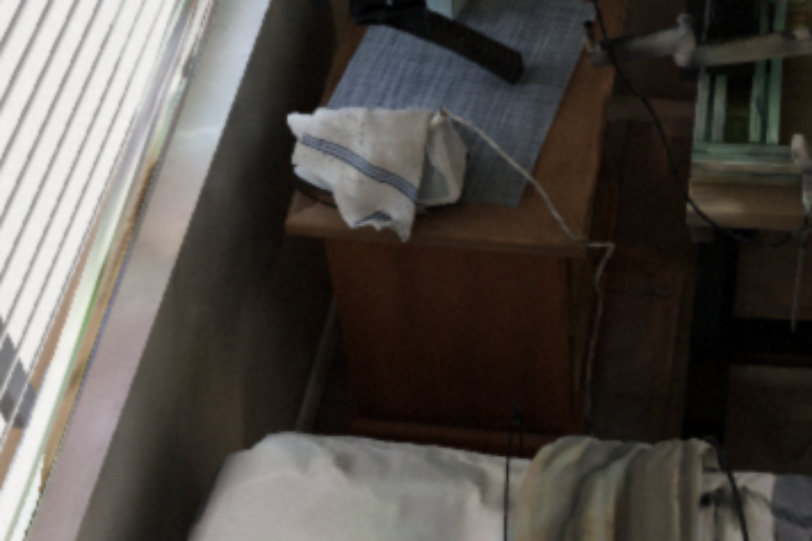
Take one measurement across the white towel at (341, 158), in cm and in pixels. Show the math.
Actual span: about 17.8 cm
Edge pixels: (294, 148), (421, 176)
Apparent span = sqrt((421 - 294)^2 + (176 - 148)^2) = 130 px
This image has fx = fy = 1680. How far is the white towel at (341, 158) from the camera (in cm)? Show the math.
Distance from the camera = focal length * actual span / apparent span = 1680 * 17.8 / 130 = 230.0 cm
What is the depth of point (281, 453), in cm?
214.4
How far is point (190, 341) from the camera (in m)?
2.257
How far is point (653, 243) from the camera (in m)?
3.129
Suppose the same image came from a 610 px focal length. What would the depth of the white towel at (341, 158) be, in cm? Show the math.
Distance from the camera = focal length * actual span / apparent span = 610 * 17.8 / 130 = 83.5 cm
